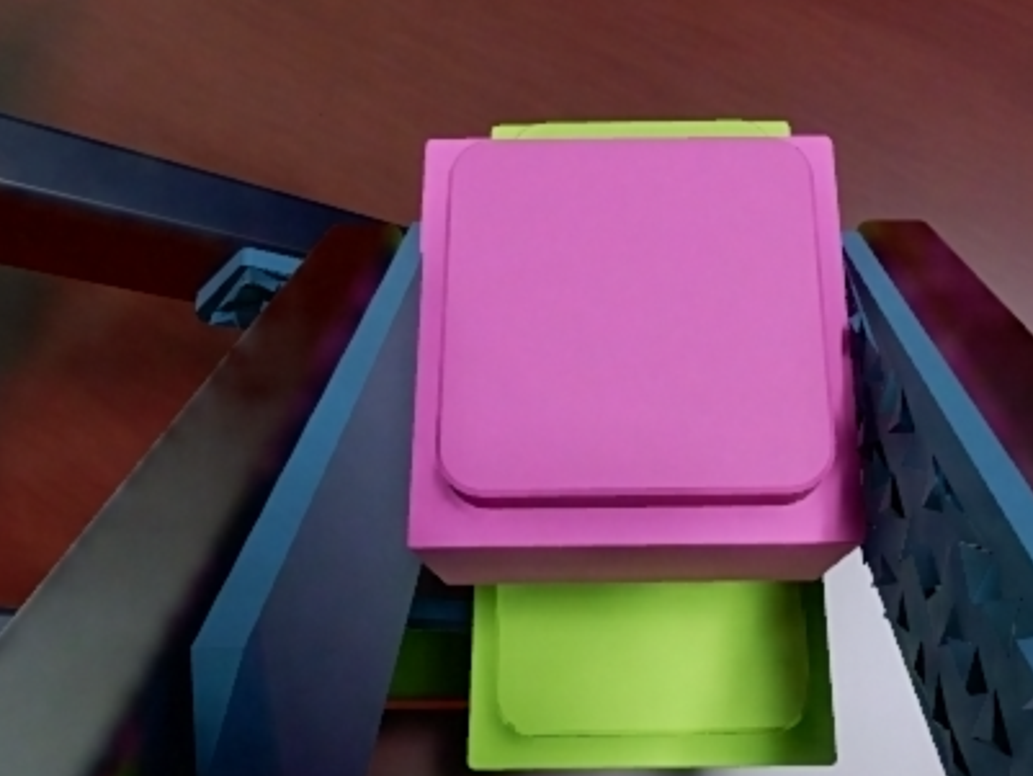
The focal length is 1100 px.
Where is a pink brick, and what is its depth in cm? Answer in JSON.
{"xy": [696, 341], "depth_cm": 7.5}
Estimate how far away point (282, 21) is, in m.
0.181
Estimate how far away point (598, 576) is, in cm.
8.9
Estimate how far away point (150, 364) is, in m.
0.159
